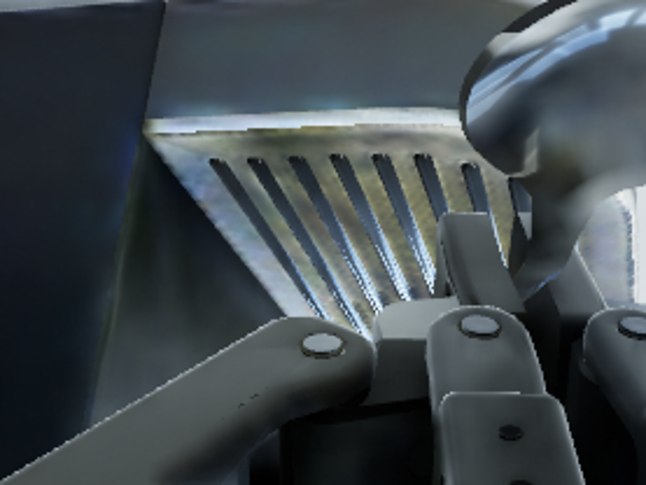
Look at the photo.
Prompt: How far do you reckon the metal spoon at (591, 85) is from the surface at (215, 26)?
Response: 6.7 inches

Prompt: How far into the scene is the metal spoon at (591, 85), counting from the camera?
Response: 4.9 inches

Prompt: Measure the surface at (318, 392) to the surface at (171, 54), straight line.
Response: 7.0 inches

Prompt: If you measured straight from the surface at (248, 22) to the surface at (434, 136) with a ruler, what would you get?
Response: 2.3 inches

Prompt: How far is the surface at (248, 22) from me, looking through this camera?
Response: 11.0 inches

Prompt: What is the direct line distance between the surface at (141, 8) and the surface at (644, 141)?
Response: 7.3 inches

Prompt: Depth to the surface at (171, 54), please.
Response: 11.1 inches

